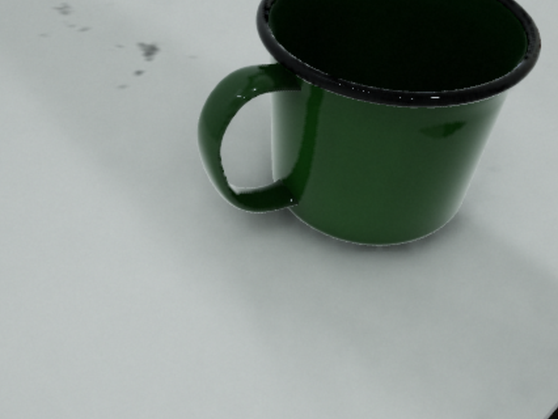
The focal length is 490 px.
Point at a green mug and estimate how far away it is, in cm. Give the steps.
Location: (396, 147)
Edges: (260, 41), (480, 158)
Span in pixels = √((480 − 260)² + (158 − 41)²) = 249 px
Physical span ≈ 8.6 cm
Depth = focal length × physical span ÷ span in pixels = 490 × 8.6 ÷ 249 = 16.9 cm
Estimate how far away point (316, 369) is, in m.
0.171
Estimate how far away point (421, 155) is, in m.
0.164
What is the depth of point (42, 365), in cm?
16.8
